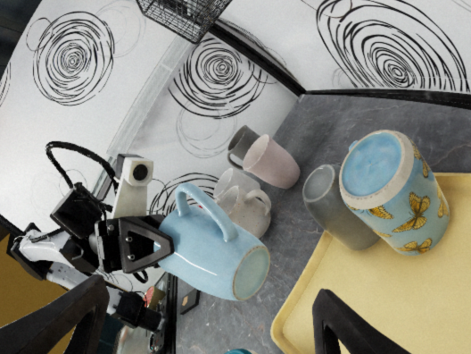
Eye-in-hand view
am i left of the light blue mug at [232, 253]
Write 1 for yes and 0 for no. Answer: 1
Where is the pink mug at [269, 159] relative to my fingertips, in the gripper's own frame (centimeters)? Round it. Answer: 10 centimeters to the right, 8 centimeters down and 37 centimeters forward.
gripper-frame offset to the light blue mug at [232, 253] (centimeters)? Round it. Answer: 2 centimeters to the right, 6 centimeters down and 10 centimeters forward.
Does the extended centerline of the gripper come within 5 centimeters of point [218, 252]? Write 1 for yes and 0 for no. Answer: 0
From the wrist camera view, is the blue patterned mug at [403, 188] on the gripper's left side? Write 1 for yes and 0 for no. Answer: 0
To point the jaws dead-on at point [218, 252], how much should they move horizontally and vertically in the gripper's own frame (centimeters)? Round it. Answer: 1 centimeter to the right and 6 centimeters down.
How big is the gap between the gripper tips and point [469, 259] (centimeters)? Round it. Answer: 24 centimeters.
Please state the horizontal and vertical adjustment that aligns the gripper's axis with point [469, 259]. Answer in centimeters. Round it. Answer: 24 centimeters to the right and 4 centimeters down.
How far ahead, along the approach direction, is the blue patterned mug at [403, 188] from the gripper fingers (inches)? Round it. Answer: 3 inches.
